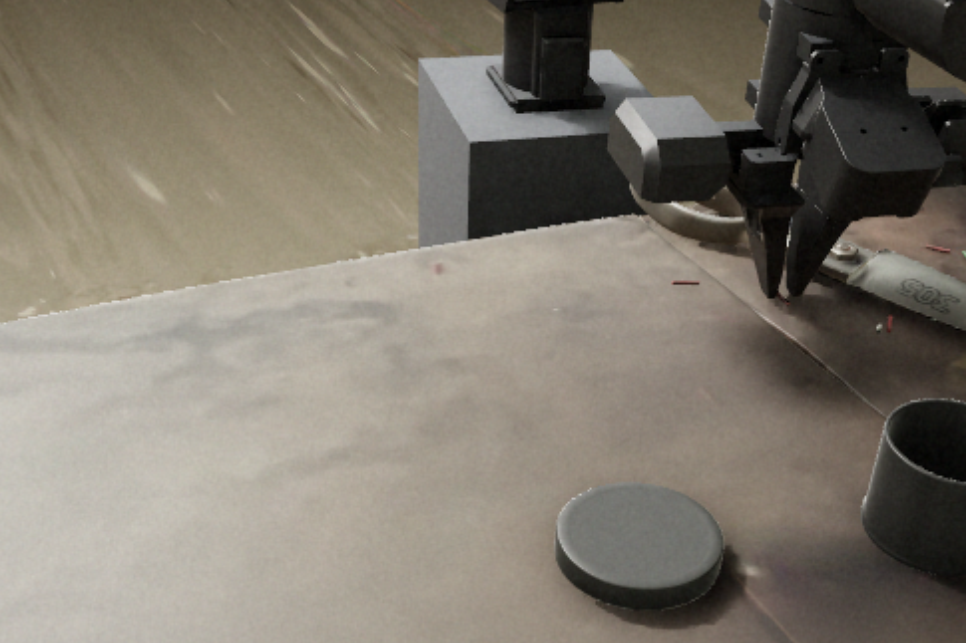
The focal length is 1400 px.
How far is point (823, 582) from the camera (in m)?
0.531
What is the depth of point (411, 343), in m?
0.641
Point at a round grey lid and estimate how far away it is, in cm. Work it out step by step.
Position in the image: (610, 554)
Edges: (555, 534), (722, 558)
Apparent size = sqrt((722 - 555)**2 + (558 - 534)**2) = 169 px
True size ~ 6.3 cm
Distance = focal length * true size / apparent size = 1400 * 6.3 / 169 = 52.2 cm
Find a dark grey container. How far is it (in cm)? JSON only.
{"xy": [963, 452], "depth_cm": 57.3}
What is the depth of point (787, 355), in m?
0.667
